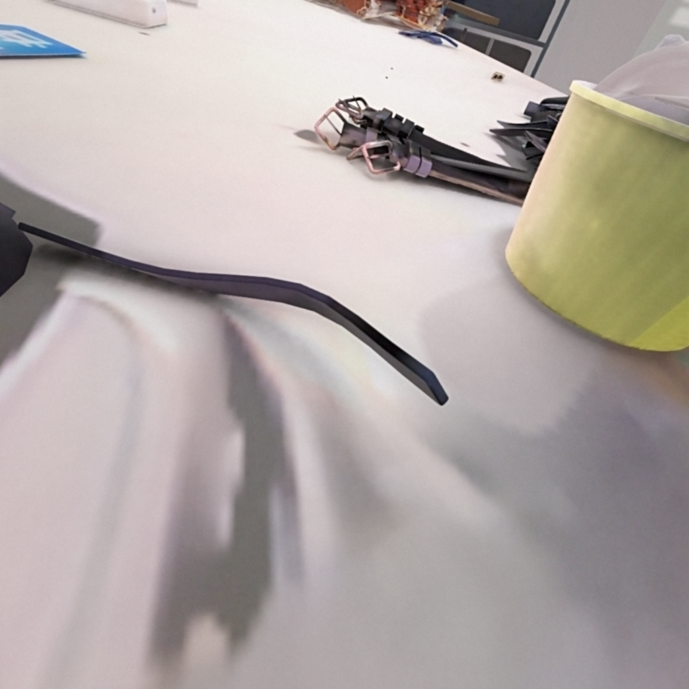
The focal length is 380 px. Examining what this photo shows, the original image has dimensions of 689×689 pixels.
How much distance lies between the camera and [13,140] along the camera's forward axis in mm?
204

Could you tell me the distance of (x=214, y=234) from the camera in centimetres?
18.3

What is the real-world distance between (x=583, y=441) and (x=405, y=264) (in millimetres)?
113

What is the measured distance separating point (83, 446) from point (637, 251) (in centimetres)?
20.5

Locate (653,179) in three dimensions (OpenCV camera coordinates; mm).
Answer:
(114, -61, 142)

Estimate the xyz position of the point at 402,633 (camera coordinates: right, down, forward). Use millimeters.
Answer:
(13, 65, 86)

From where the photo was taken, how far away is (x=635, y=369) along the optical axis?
17.8cm

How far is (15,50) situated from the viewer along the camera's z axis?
29.2cm

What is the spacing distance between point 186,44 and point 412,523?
22.48 inches

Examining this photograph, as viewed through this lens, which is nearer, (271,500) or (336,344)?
(271,500)

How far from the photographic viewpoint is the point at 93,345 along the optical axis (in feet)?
0.40

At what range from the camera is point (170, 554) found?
0.09m

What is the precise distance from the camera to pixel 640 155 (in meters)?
0.14

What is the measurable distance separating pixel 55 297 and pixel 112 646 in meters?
0.11

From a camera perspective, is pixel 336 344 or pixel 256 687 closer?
pixel 256 687

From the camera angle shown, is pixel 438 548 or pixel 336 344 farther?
pixel 336 344

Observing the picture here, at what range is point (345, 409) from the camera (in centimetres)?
12.7
